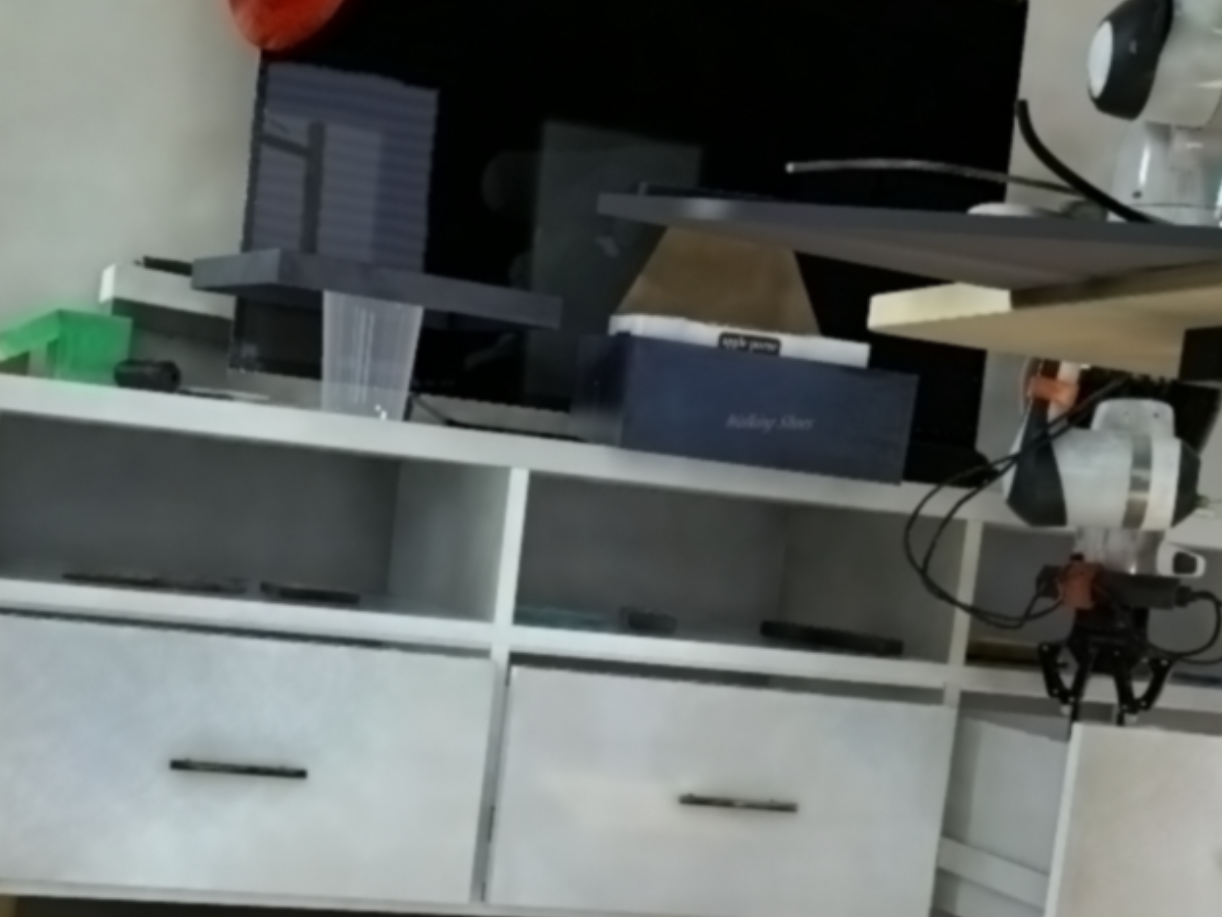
Input: Find the true width of the dark blue box at [678, 400]. No need to be exact.
Output: about 12 cm
Input: Give an estimate of the overall length of the dark blue box at [678, 400]. No need to be exact.
Output: about 38 cm
Input: Determine the distance from the drawer at [128, 769] to the dark box lid at [290, 279]. No need to be exact.
Output: about 50 cm
Input: Looking at this photo, what's the depth of the drawer at [128, 769]? No need to be exact.
Output: about 197 cm
Input: what is distance of the dark box lid at [290, 279] to the camera
No need to be exact.
Output: about 192 cm
